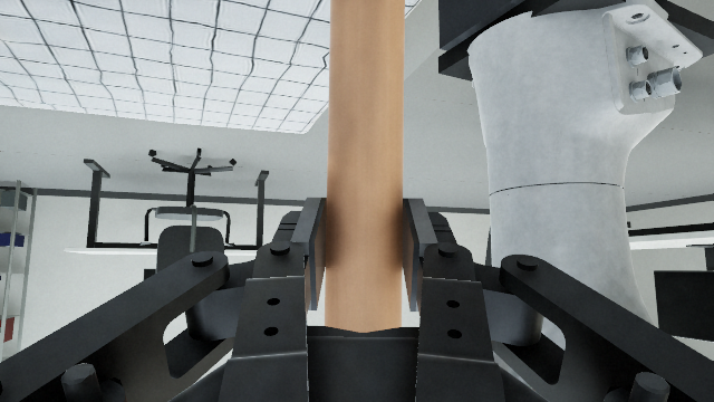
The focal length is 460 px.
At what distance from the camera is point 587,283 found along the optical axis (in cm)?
34.2

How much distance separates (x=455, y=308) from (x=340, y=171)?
0.07m

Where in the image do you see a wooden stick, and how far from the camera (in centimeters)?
[353,188], 14.6 centimeters

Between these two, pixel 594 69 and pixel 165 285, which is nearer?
pixel 165 285

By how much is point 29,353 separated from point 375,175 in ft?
0.32

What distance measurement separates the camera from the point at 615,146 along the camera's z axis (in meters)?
0.37

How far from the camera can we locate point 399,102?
6.05 inches

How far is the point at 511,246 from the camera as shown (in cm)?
37.8

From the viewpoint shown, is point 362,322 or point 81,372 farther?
point 362,322

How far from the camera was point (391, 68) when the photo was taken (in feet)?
0.49

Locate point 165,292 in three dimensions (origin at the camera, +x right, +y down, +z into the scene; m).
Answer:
(-0.042, 0.020, 0.100)

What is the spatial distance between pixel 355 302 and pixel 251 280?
0.06 m

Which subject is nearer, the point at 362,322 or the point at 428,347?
the point at 428,347

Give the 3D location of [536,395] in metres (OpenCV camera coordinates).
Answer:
(0.029, 0.032, 0.074)

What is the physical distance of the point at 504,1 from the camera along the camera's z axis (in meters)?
0.39

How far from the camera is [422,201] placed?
152 mm

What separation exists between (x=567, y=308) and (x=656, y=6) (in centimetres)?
37.1

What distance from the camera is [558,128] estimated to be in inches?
14.35
